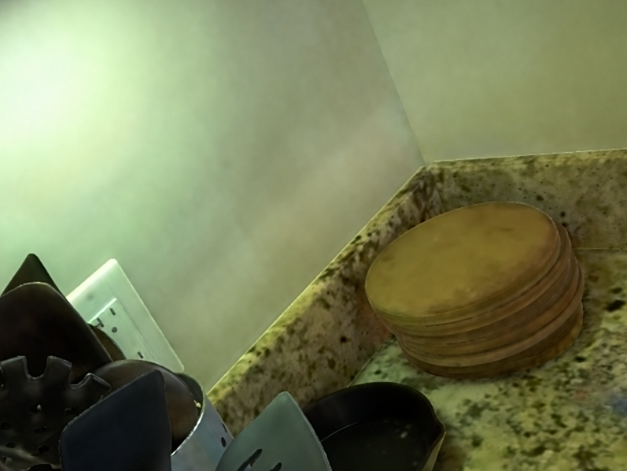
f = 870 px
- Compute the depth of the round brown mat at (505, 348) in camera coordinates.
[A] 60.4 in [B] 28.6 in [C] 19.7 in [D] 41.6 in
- B
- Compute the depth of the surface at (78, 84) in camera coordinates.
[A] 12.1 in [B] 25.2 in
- B
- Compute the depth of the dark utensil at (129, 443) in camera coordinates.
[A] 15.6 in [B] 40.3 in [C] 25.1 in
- A
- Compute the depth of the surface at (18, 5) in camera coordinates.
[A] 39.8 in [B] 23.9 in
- B
